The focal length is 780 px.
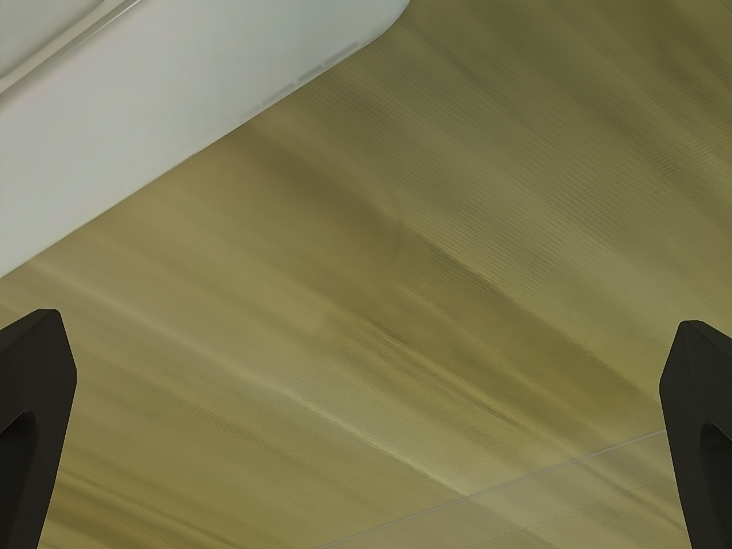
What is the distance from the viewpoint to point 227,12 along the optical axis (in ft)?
0.59

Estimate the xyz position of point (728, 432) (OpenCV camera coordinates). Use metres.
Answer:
(0.045, 0.020, 0.097)

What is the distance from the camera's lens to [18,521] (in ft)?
0.33

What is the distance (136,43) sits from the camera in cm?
18.3

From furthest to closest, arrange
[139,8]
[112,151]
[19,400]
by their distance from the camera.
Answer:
[112,151], [139,8], [19,400]

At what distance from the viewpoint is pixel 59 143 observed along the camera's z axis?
198 mm

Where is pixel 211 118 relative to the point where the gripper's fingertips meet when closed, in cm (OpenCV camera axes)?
(-3.9, -4.9, 7.8)

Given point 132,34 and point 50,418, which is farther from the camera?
point 132,34

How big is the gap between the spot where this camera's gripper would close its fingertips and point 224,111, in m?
0.10

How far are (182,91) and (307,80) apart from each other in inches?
1.20

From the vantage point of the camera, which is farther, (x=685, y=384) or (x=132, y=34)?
(x=132, y=34)

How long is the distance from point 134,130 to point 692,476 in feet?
0.49

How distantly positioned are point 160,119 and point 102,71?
0.02 metres

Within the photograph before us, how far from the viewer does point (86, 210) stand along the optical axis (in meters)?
0.21

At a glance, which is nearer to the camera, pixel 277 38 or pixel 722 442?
pixel 722 442

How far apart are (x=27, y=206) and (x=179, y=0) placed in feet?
0.24

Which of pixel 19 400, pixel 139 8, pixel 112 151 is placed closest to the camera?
pixel 19 400

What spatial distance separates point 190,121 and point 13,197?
5.4cm

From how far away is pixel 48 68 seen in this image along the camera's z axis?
18.7 cm

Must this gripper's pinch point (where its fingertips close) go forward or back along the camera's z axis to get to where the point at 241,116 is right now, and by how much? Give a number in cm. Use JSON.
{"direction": "forward", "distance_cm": 7.8}

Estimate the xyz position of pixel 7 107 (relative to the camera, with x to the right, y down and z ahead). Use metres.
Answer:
(-0.088, -0.041, 0.192)

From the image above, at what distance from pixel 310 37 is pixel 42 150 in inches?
2.96

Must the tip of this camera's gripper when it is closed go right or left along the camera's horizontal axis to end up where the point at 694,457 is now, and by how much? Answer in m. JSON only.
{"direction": "right", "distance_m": 0.044}

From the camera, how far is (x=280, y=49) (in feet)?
0.60

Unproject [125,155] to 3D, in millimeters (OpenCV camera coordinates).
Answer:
(-61, -30, 200)

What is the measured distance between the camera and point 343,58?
0.18 meters

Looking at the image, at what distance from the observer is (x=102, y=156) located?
0.658 ft
